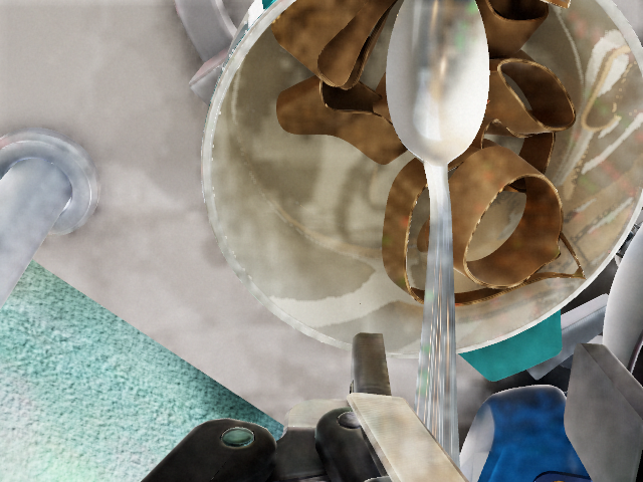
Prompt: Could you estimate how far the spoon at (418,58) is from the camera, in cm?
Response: 21.8

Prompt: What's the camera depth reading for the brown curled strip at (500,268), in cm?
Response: 24.2

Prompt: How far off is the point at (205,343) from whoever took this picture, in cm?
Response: 33.5

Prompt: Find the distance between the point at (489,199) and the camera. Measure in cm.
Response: 22.7

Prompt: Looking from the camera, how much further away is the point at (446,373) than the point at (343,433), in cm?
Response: 8.3

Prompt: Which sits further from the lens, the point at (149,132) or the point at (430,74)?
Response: point at (149,132)

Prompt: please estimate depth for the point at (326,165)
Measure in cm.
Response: 26.5

